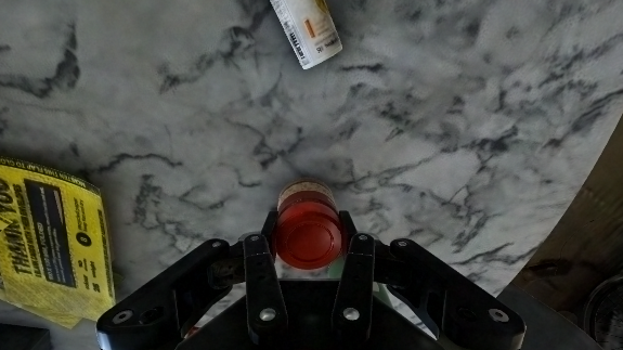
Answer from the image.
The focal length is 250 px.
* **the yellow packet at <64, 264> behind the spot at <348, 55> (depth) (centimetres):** 2.8
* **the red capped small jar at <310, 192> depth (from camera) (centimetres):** 17.0
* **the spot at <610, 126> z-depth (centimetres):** 22.1
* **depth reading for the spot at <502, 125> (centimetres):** 21.0
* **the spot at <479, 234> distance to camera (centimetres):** 25.7
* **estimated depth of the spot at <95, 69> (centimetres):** 16.3
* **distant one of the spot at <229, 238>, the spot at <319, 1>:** spot at <229, 238>
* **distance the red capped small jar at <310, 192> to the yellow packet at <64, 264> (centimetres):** 21.8
